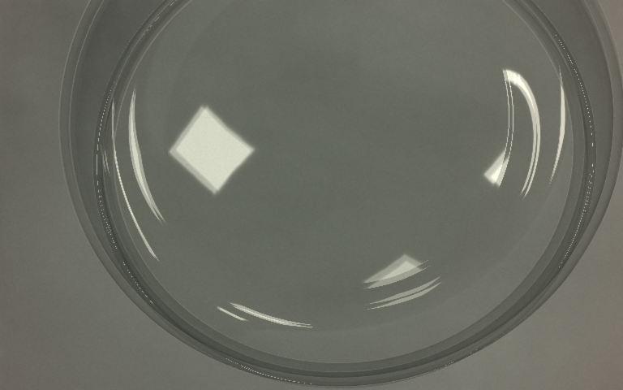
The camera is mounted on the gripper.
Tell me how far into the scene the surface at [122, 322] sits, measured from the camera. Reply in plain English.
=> The surface at [122, 322] lies at roughly 13.4cm from the camera.
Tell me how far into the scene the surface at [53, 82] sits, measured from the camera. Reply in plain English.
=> The surface at [53, 82] lies at roughly 11.2cm from the camera.
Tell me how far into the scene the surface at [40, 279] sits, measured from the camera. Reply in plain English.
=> The surface at [40, 279] lies at roughly 13.0cm from the camera.
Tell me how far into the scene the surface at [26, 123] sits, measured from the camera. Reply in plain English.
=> The surface at [26, 123] lies at roughly 11.6cm from the camera.
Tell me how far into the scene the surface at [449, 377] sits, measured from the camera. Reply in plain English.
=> The surface at [449, 377] lies at roughly 14.0cm from the camera.
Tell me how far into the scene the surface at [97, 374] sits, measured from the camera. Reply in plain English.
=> The surface at [97, 374] lies at roughly 14.0cm from the camera.
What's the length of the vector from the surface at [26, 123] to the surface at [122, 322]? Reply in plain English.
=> The real-world distance between the surface at [26, 123] and the surface at [122, 322] is approximately 4.5cm.
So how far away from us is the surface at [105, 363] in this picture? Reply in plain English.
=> The photo places the surface at [105, 363] at a depth of 13.9cm.
